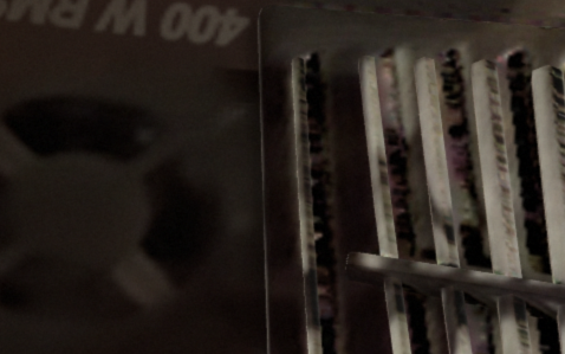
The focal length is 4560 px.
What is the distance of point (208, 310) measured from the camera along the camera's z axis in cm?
57.0

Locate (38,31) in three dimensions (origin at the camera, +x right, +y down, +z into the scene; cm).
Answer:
(-3.2, -1.9, 59.6)

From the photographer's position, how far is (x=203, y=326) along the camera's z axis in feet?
1.86

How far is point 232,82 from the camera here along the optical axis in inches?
23.35

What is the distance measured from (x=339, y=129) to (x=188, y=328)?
0.04 m

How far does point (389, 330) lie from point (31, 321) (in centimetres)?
4.4

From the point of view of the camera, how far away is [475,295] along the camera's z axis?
57.0 cm

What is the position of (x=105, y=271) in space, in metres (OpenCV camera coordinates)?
(-0.022, 0.012, 0.573)

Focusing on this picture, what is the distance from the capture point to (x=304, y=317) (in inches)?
22.34

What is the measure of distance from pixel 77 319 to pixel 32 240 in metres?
0.01

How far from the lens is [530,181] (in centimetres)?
58.4

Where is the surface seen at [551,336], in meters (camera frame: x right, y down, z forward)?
(0.034, 0.020, 0.569)

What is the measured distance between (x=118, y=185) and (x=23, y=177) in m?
0.01

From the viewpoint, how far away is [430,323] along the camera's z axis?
569mm

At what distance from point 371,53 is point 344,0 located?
11 millimetres

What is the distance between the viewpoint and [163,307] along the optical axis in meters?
0.57

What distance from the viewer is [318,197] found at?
58.0 cm

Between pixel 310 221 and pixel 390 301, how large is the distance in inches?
0.61
